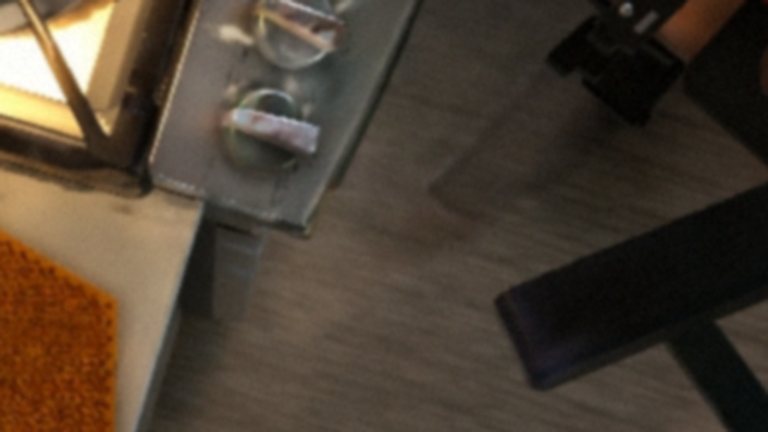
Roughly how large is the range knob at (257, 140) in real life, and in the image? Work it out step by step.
Physical size ≈ 5.3 cm
Opposite edges: (234, 162), (297, 104)
Size in pixels = √((297 − 234)² + (162 − 104)²) = 86 px
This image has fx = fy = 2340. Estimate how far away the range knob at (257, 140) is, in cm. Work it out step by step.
Distance = focal length × physical size / size in pixels = 2340 × 5.3 / 86 = 144.2 cm
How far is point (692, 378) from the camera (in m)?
1.114
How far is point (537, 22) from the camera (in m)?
2.374
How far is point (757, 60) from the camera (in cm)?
145.4
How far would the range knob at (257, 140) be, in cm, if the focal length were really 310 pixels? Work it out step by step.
Distance = focal length × physical size / size in pixels = 310 × 5.3 / 86 = 19.1 cm
